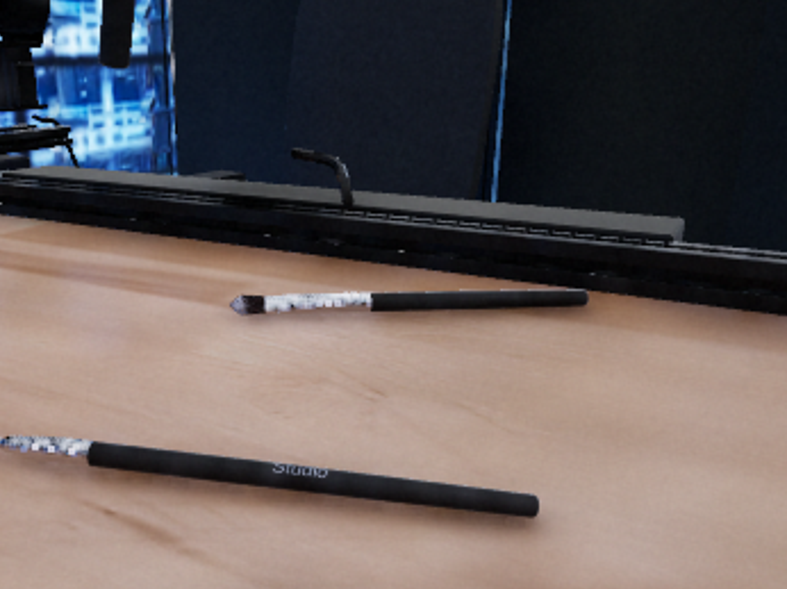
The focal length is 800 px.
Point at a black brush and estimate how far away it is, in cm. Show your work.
Position in the image: (535, 296)
Edge pixels: (230, 305), (589, 297)
Apparent span = √((589 − 230)² + (305 − 297)²) = 359 px
Real span ≈ 13.7 cm
Depth = focal length × real span / apparent span = 800 × 13.7 / 359 = 30.5 cm
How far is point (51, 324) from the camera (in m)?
0.300
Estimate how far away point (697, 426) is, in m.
0.213
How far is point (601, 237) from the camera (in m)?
0.335
